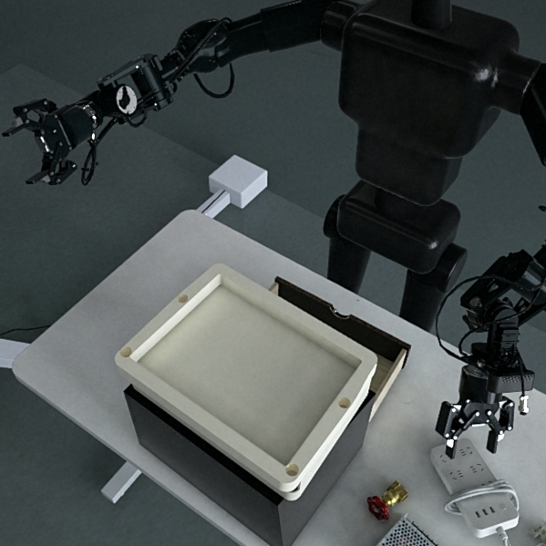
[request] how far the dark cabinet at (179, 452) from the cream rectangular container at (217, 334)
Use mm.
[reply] The distance is about 224 mm.
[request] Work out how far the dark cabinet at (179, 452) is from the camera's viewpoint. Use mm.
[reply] 1175 mm.
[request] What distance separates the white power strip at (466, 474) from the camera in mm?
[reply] I'd estimate 1233 mm.
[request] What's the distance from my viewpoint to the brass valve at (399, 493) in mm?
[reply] That's 1227 mm.
